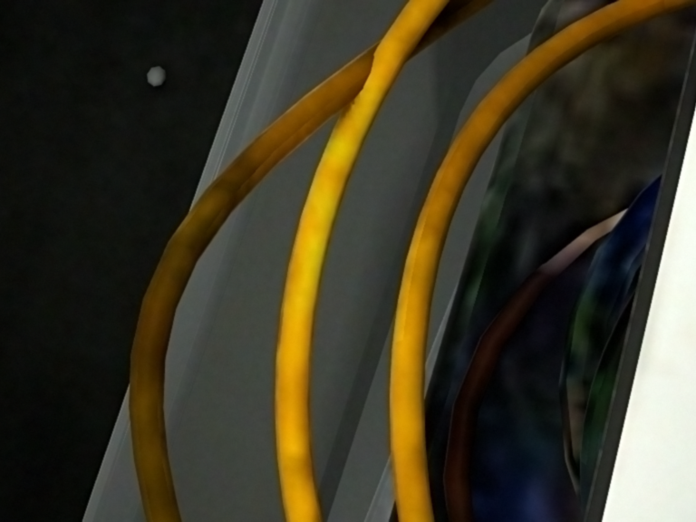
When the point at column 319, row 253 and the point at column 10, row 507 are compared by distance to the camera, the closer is the point at column 319, row 253.
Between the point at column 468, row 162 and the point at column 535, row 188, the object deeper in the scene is the point at column 535, row 188.
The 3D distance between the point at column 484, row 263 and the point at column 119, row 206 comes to 23.5 in.
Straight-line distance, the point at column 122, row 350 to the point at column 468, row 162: 27.0 in.
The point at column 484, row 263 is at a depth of 27.9 in.
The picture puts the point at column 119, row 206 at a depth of 51.1 in.
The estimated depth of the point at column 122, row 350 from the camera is 50.4 in.
